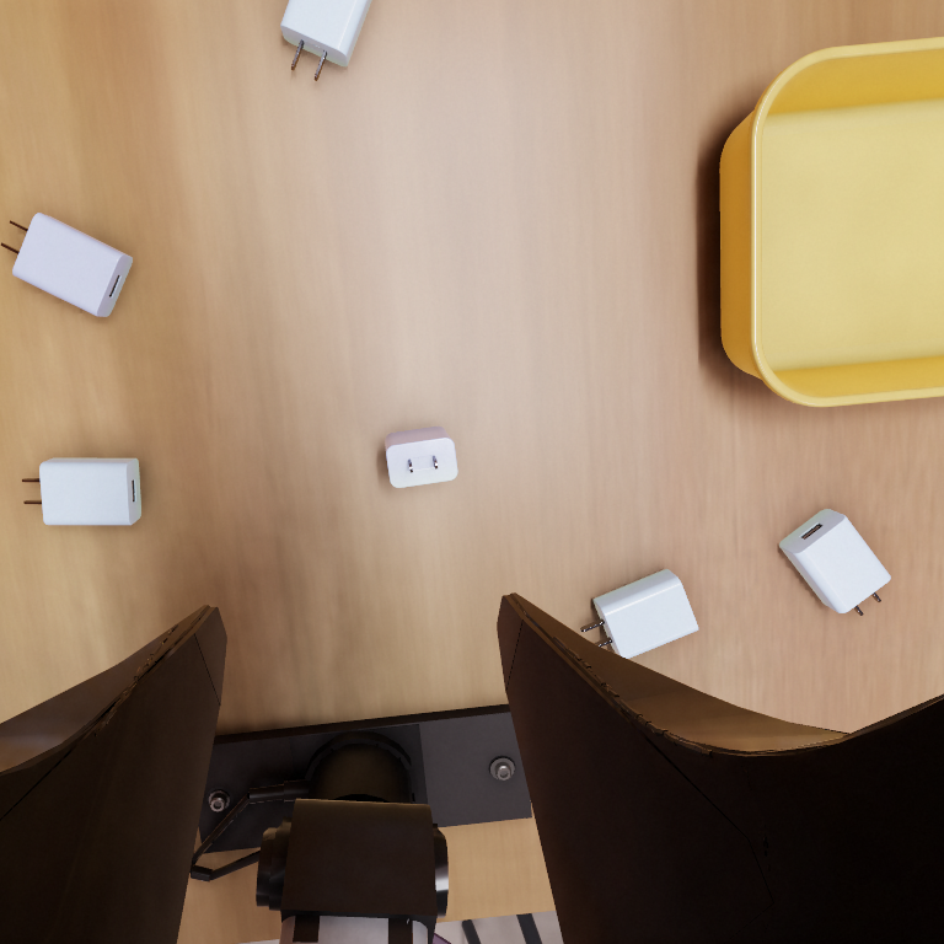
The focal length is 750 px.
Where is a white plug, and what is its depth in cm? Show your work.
Pixel: (824, 543)
Edges: (806, 522), (863, 599)
Size in the image = √((863 - 806)² + (599 - 522)²) = 96 px
True size ≈ 5.3 cm
Distance = focal length × true size / size in the image = 750 × 5.3 / 96 = 41.4 cm
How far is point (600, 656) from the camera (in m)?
0.103
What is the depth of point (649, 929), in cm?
7.9
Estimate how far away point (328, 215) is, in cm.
41.2
